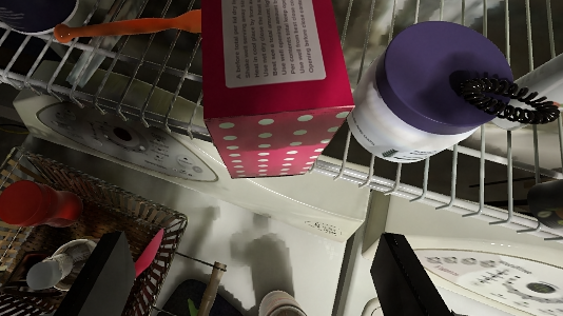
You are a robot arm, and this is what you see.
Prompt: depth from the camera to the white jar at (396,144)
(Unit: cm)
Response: 24.4 centimeters

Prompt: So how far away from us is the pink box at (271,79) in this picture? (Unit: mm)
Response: 125 millimeters

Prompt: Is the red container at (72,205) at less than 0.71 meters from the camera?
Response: Yes

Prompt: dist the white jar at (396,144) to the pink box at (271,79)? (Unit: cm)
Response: 15.5 centimeters

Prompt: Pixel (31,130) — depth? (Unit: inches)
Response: 20.3 inches

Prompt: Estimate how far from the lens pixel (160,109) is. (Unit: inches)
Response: 16.9 inches

